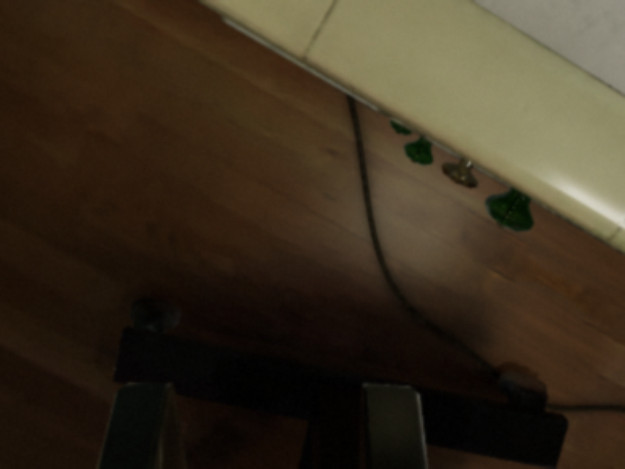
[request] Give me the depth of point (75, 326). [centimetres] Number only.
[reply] 134
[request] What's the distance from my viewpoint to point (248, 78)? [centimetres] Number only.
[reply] 127
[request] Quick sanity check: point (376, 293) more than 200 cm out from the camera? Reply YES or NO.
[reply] NO
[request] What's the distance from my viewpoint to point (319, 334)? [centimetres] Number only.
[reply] 135
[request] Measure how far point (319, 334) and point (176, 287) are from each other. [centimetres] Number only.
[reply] 22
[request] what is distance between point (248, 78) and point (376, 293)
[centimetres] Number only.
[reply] 36
